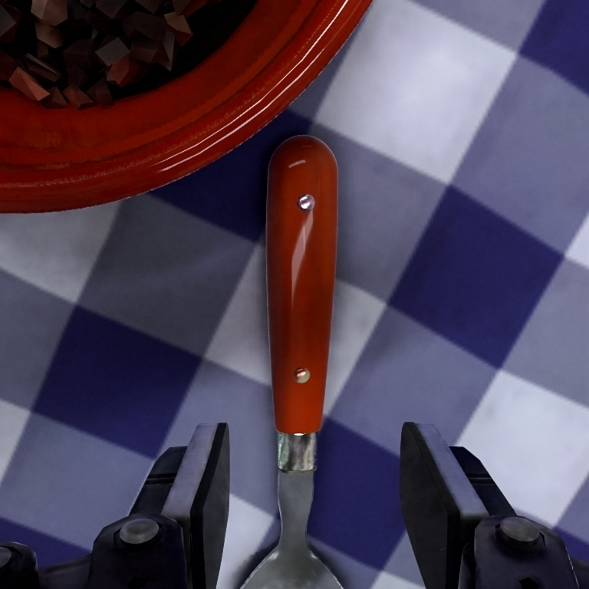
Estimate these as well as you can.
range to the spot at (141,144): 11.3 centimetres.
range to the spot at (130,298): 17.0 centimetres.
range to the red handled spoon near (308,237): 15.3 centimetres.
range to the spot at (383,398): 17.7 centimetres.
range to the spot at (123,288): 16.9 centimetres.
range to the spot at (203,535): 8.7 centimetres.
